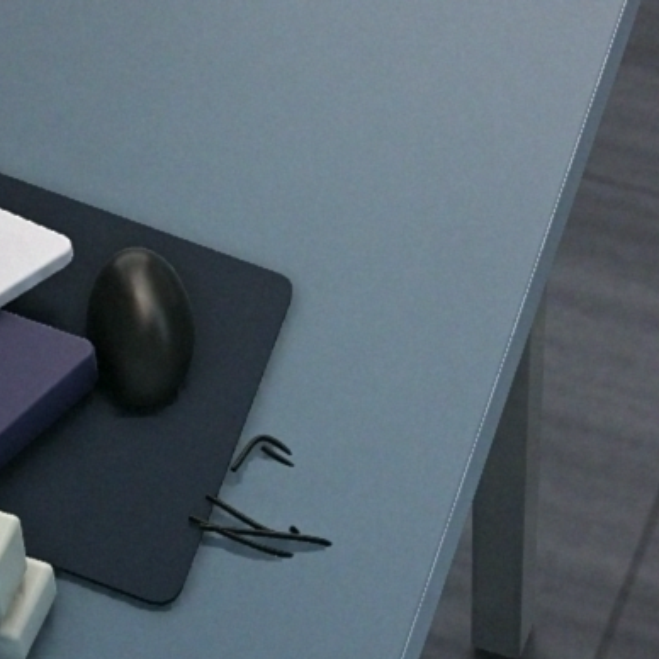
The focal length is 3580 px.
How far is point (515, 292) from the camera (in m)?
2.035
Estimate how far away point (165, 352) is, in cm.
199.2
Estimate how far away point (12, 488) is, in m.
1.975
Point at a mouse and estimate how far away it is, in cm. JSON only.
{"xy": [145, 343], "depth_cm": 199.0}
